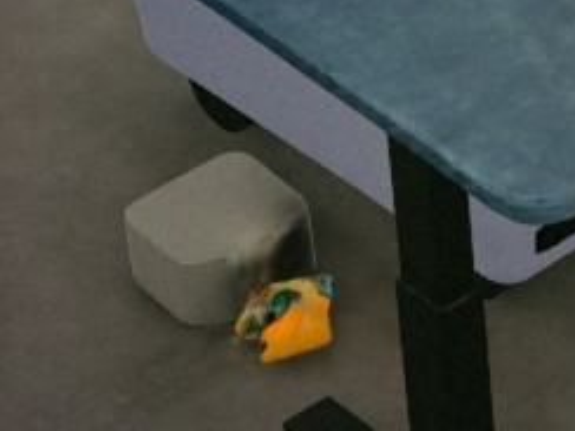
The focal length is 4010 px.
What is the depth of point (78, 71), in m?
5.239
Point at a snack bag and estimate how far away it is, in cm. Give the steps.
Pixel: (286, 309)
Edges: (238, 332), (327, 306)
Apparent span = √((327 - 238)² + (332 - 306)²) = 93 px
Real span ≈ 10.9 cm
Distance from the camera = focal length · real span / apparent span = 4010 · 10.9 / 93 = 470.0 cm
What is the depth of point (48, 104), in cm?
518.4
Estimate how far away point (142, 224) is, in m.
4.814
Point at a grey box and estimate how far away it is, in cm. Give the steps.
Pixel: (248, 246)
Edges: (139, 285), (301, 197)
Apparent span = √((301 - 139)² + (285 - 197)²) = 184 px
Real span ≈ 22.6 cm
Distance from the camera = focal length · real span / apparent span = 4010 · 22.6 / 184 = 492.5 cm
